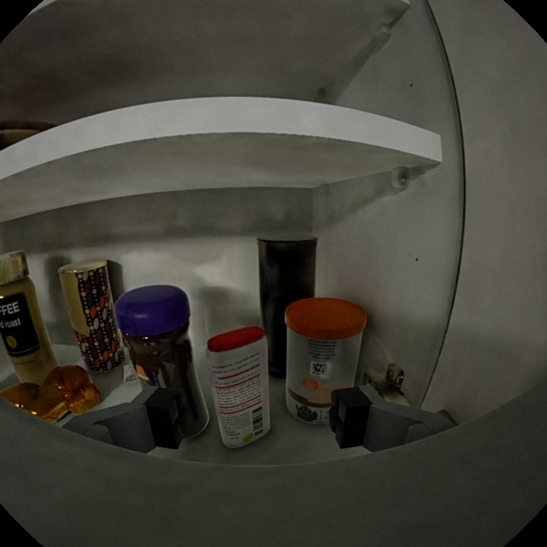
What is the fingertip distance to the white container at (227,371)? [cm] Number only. 8.8
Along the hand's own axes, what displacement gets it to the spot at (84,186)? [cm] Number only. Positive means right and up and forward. (-15.6, 12.6, 8.7)
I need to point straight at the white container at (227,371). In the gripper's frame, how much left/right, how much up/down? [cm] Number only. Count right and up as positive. (-2.3, -2.1)
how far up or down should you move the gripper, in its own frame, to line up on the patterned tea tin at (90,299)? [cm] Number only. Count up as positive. 1.5
